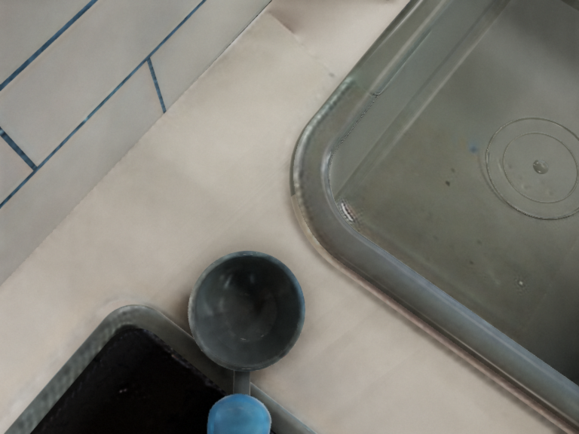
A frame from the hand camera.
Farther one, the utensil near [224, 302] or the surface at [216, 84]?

The surface at [216, 84].

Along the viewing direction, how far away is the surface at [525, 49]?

309 mm.

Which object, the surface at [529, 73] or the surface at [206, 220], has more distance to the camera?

The surface at [529, 73].

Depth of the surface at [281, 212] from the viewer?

207 mm.

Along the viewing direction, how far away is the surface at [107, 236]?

200 mm.

